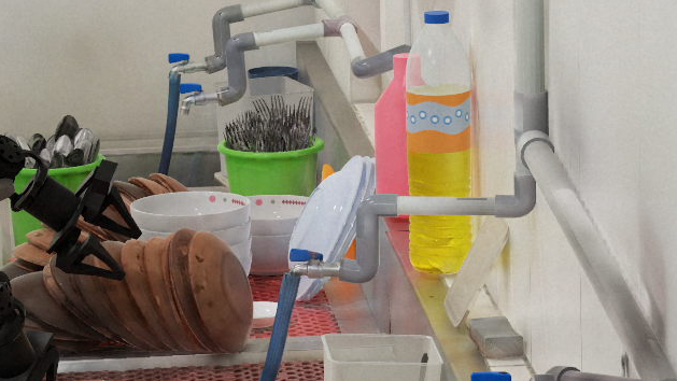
Operator: distance from camera to the yellow soap bottle located at (447, 154)?
Robot: About 5.14 m
Operator: What distance separates the surface at (496, 214) from the yellow soap bottle located at (447, 154)?
Robot: About 0.52 m
Operator: From this vantage point, how far off is the cream plastic lid located at (466, 293)?
Robot: About 4.93 m
Operator: distance camera the surface at (103, 306)
Robot: About 5.40 m
Operator: How far away does the surface at (496, 214) sit from the point where this was shot?
Robot: About 4.63 m
